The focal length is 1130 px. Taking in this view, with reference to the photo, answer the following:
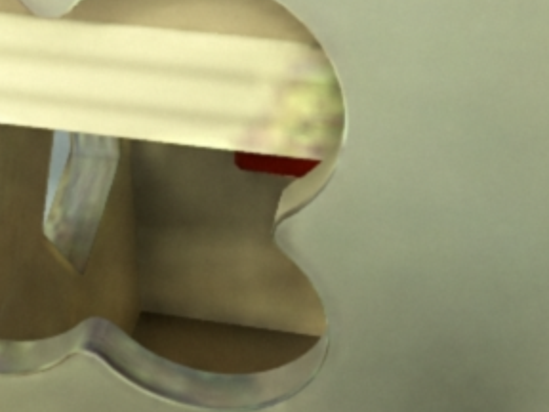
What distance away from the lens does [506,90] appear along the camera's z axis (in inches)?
2.74

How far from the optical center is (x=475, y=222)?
76mm

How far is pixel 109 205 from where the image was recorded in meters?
0.208

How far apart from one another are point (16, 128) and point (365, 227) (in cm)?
8.8

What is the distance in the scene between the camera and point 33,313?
171 millimetres

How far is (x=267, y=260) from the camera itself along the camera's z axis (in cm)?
23.0

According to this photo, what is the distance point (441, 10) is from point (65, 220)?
0.475ft

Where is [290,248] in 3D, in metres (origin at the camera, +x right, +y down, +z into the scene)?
(0.001, 0.003, 0.080)

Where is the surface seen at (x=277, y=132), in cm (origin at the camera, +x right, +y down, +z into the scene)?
(0.0, -0.5, 8.1)

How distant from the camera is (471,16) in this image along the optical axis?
0.067 m

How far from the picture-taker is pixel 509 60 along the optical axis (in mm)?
68

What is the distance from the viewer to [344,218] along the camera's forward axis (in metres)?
0.077

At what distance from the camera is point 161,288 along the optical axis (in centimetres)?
24.0

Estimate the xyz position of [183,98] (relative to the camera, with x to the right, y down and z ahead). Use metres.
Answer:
(-0.006, -0.008, 0.081)

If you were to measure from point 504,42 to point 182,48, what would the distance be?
0.88 inches
